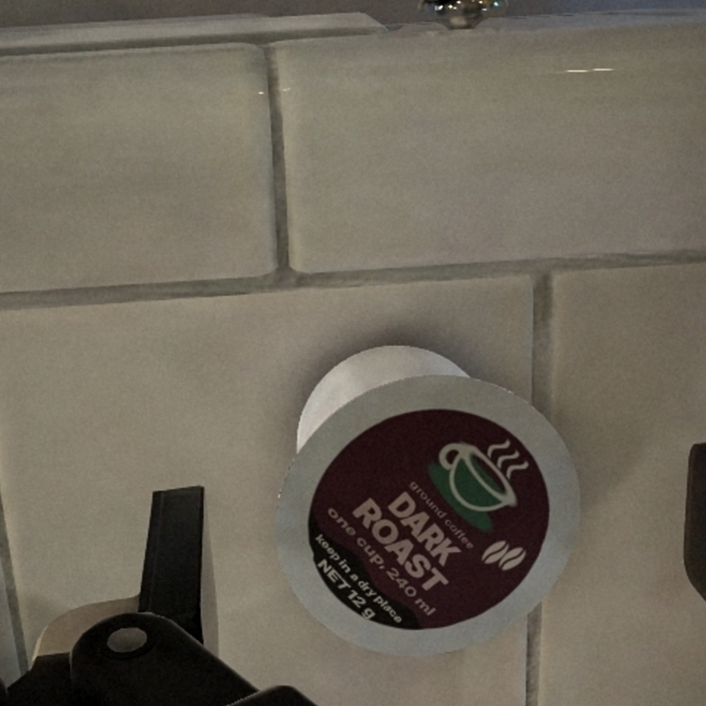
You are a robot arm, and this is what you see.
To be in line with the small cup, the fingertips should slide 0.5 centimeters to the left.
Aiming the tool tip at the spot at column 346, row 665 without moving forward requires 0.5 centimeters to the left and 6.6 centimeters down.
The lateral offset of the spot at column 508, row 646 from the gripper fingertips is 3.1 centimeters to the right.
For the arm to point straight at the spot at column 508, row 646, its up/down shift in the gripper's own frame is 6.2 centimeters down.
Ignoring sideways offset, the small cup is ahead of the fingertips along the tool axis by 1.2 centimeters.
For the fingertips to be even with the spot at column 508, row 646, the arm must advance 5.8 centimeters.
The left/right displacement of the spot at column 5, row 658 relative to the tool tip is 8.0 centimeters to the left.
